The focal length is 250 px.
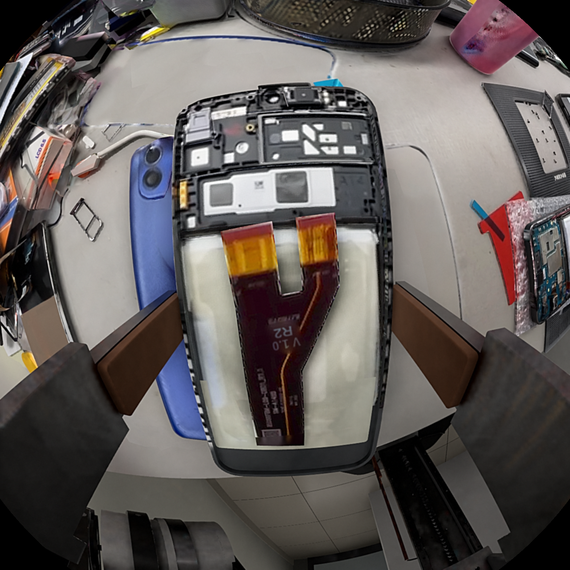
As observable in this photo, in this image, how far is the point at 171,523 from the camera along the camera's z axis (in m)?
0.126

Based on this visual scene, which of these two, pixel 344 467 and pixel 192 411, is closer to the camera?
pixel 344 467

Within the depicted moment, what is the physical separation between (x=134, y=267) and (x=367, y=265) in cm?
10.2

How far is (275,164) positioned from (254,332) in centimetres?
5.4

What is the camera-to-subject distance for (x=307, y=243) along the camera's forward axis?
2.61 inches

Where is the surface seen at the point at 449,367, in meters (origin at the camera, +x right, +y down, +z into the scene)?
(0.036, 0.018, 0.044)

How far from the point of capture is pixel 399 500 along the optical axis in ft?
1.371

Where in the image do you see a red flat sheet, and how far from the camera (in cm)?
(506, 246), 11.3 cm

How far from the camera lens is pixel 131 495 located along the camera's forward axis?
547 mm

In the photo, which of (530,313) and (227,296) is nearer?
(227,296)

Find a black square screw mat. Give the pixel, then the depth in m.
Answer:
(535,183), 0.104 m

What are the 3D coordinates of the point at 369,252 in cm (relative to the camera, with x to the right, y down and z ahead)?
(2.8, -1.1, 7.8)

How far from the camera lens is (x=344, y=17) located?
7.4cm

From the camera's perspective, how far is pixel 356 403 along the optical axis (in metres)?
0.086

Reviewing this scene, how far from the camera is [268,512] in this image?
1.140 m

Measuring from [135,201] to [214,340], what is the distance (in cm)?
7.6

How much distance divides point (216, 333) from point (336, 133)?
8.2 cm

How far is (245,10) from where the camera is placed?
0.298ft

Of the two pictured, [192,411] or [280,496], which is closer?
[192,411]
